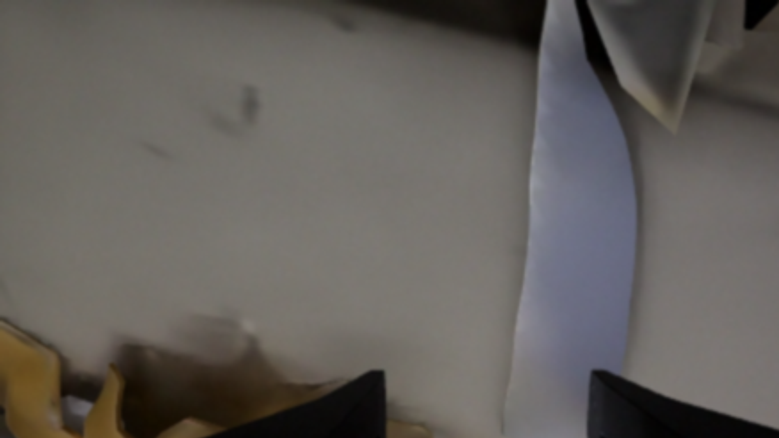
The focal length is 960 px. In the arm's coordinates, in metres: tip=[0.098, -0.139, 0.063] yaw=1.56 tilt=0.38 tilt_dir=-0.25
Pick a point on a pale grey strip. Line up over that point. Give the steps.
Pale grey strip: at (559, 289)
Going straight down, the gripper lands at: (501, 244)
Offset right in the picture ≈ 0.014 m
Offset up in the picture ≈ -0.010 m
Picture right, in the arm's axes = (cos(yaw), sin(yaw)) = (cos(1.56), sin(1.56)) = (0.011, 1.000)
Picture up, in the arm's axes = (-sin(yaw), cos(yaw)) = (-1.000, 0.011)
Move = offset right × picture right + offset up × picture up = 0.014 × (0.011, 1.000) + (-0.010) × (-1.000, 0.011) = (0.010, 0.014) m
Goal = tip + move = (0.098, -0.139) + (0.010, 0.014) = (0.108, -0.125) m
Distance to move = √(0.010² + 0.014²) = 0.017 m
Already lined up (within 0.02 m)? 0.017 < 0.02, so yes
